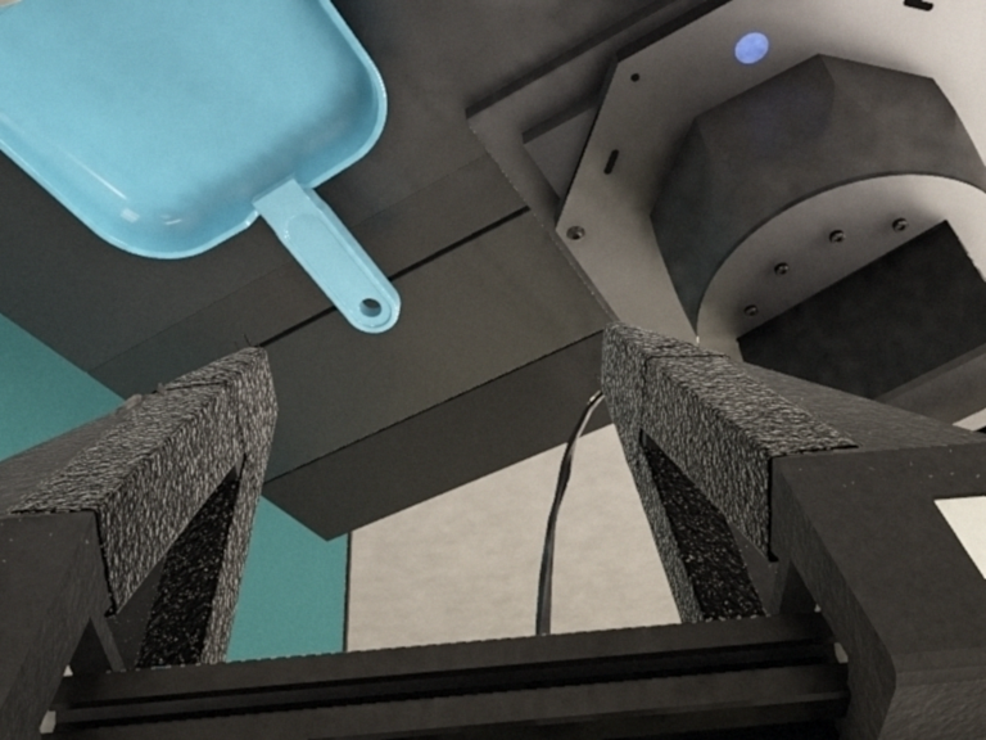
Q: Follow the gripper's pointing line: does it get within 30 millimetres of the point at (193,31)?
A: No.
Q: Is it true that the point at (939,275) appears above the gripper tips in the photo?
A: Yes.
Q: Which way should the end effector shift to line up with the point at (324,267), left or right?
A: Left.
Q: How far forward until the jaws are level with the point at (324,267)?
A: 242 millimetres.
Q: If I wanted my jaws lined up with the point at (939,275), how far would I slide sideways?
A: 178 millimetres to the right.
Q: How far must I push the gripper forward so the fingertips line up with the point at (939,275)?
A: 144 millimetres.
